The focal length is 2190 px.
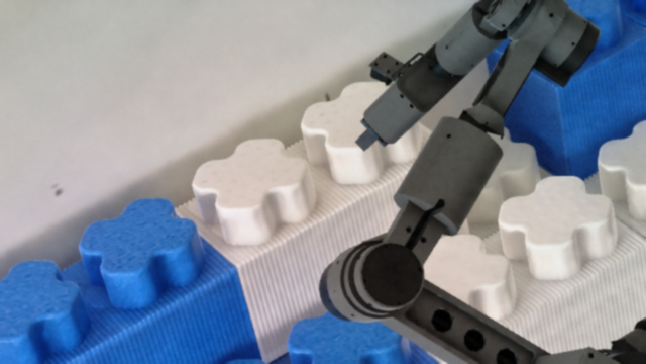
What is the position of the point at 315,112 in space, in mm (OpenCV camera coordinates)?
(-9, -81, 2581)

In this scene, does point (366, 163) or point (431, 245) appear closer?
point (431, 245)

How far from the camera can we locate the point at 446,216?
209.3 centimetres

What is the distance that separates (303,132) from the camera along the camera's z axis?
2568 millimetres

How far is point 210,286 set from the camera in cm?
245.0

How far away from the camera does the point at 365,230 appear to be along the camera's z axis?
254.4 cm

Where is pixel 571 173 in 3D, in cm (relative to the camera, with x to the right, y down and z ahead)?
(30.6, -1.1, 269.2)

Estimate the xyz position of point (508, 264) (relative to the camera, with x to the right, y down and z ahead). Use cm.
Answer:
(21.4, 9.5, 252.9)

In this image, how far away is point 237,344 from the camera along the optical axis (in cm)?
251.0

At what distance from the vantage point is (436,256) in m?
2.566

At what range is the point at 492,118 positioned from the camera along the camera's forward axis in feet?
6.972

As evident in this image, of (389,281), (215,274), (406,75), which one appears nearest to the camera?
(389,281)

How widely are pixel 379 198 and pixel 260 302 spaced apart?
0.183 meters

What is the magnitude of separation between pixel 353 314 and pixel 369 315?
2.2cm

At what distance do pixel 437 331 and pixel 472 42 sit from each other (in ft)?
0.973

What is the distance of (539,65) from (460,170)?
5.99 inches

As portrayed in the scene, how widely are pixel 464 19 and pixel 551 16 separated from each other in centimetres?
10.3

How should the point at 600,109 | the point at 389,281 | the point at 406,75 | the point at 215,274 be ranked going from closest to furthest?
the point at 389,281 < the point at 406,75 < the point at 215,274 < the point at 600,109

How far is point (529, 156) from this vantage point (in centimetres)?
268.3

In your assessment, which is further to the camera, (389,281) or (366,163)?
(366,163)

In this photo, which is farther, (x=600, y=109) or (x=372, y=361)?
(x=600, y=109)

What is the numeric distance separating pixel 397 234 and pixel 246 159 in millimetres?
466

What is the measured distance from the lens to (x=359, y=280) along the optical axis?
2086mm
